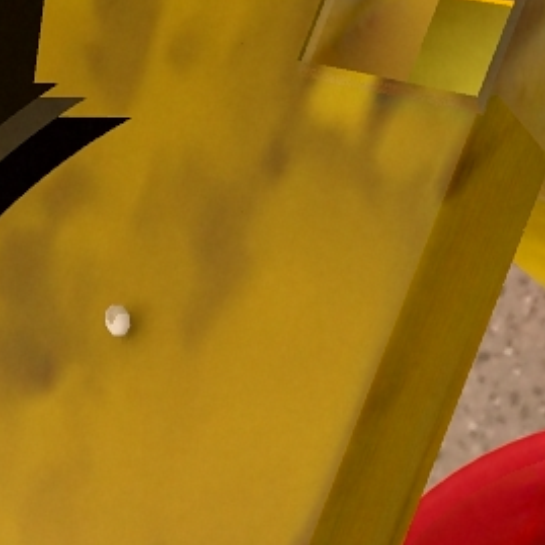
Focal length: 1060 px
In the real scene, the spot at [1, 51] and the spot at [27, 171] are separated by 2 millimeters, point to point.
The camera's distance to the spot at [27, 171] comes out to 18 millimeters.
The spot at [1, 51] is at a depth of 18 millimeters.
